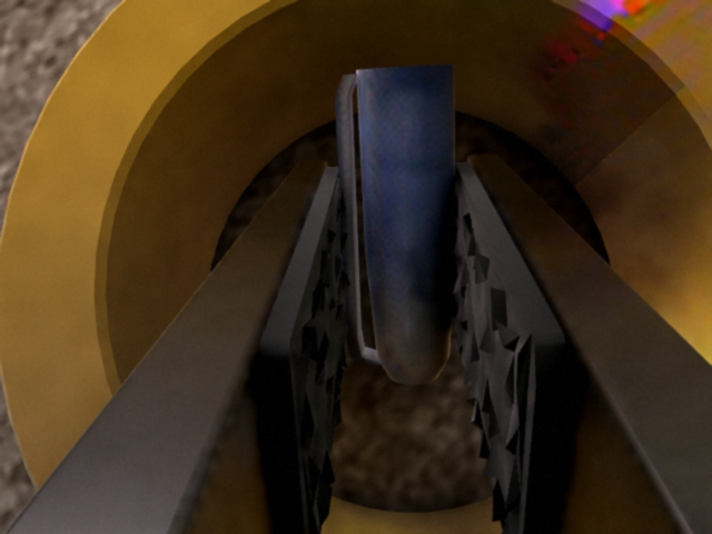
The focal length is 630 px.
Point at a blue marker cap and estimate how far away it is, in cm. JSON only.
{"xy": [418, 339], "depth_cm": 8.5}
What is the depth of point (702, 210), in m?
0.082
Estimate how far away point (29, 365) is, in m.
0.076
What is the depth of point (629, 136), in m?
0.092
